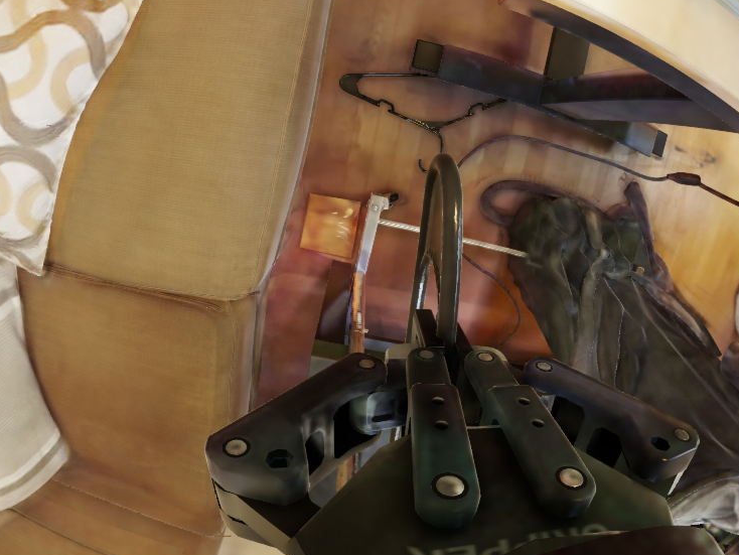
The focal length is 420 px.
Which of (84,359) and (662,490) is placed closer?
(662,490)

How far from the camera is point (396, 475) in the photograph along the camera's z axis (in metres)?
0.079

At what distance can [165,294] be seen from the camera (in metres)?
0.566

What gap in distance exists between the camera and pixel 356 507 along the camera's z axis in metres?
0.070

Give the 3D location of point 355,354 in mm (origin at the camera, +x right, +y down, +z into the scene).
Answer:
(-4, 23, 121)

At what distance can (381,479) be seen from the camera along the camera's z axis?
7.7 cm

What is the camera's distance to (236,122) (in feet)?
1.603

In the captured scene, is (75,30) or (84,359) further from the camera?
(84,359)

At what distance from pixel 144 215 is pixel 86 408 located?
451mm

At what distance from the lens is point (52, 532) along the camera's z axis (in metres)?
0.664

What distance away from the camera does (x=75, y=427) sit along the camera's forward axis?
0.684m

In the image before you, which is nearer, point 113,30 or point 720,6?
point 720,6

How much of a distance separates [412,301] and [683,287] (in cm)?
129.8

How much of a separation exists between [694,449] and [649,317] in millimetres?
879

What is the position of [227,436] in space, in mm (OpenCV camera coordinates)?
(-31, 34, 83)

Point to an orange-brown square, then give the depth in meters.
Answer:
(334,217), 0.956 meters

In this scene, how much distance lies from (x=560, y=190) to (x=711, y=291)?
0.717m

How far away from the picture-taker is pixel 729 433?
18.42 inches

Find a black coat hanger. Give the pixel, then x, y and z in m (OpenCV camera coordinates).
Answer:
[442,179], at (0.024, -0.032, 0.133)
